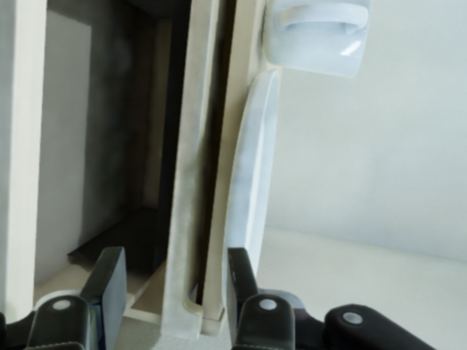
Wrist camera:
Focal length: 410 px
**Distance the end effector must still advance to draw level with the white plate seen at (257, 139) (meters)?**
Around 0.184 m

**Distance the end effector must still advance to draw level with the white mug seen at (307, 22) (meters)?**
Around 0.269 m

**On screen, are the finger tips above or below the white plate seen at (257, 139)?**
Below

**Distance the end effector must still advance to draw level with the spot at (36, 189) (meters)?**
Around 0.042 m

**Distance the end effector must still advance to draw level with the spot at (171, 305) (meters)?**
Around 0.226 m

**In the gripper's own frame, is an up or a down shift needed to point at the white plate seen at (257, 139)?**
Up

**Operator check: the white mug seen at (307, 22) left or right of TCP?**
Right

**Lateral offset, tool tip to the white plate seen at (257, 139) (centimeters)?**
Right: 5.3 cm

